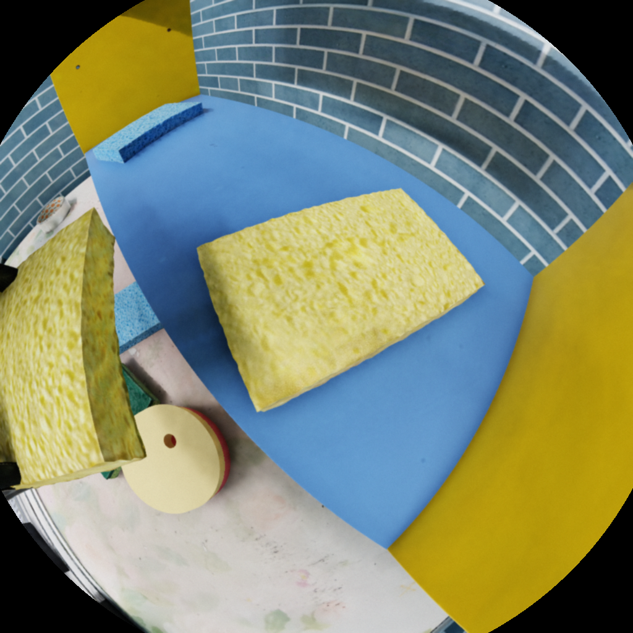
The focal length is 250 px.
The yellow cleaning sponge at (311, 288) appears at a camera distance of 3.7 inches.
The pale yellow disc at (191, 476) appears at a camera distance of 6.2 inches.
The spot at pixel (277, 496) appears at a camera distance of 7.4 inches.
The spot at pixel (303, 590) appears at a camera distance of 5.5 inches.
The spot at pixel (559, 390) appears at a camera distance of 2.2 inches.
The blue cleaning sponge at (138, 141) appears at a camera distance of 6.1 inches.
